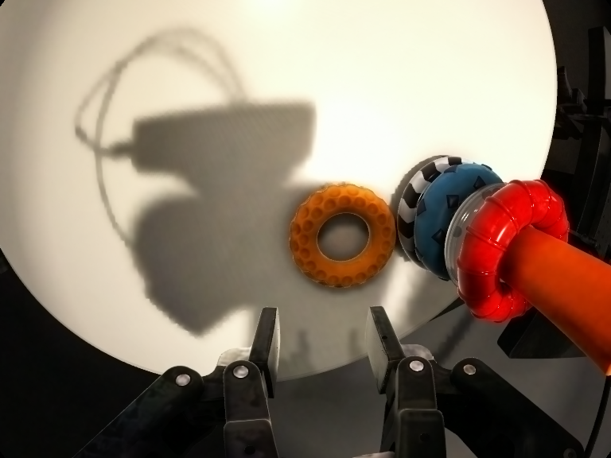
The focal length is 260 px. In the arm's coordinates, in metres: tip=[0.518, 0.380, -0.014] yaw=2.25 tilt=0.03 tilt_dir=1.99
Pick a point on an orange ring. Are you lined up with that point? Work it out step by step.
Orange ring: at (309, 261)
Where the gripper would land: (312, 252)
Offset right in the image ≈ -0.002 m
Offset up in the image ≈ -0.007 m
Image right, in the arm's axes = (cos(yaw), sin(yaw)) = (cos(2.25), sin(2.25)) = (-0.628, 0.778)
Image up, in the arm's axes = (-sin(yaw), cos(yaw)) = (-0.778, -0.628)
Move = offset right · image right + offset up · image up = -0.002 · (-0.628, 0.778) + (-0.007) · (-0.778, -0.628) = (0.007, 0.003) m
Goal = tip + move = (0.518, 0.380) + (0.007, 0.003) = (0.525, 0.383) m
Distance to move = √(0.007² + 0.003²) = 0.008 m
Lined up (within 0.02 m)? 0.008 < 0.02, so yes
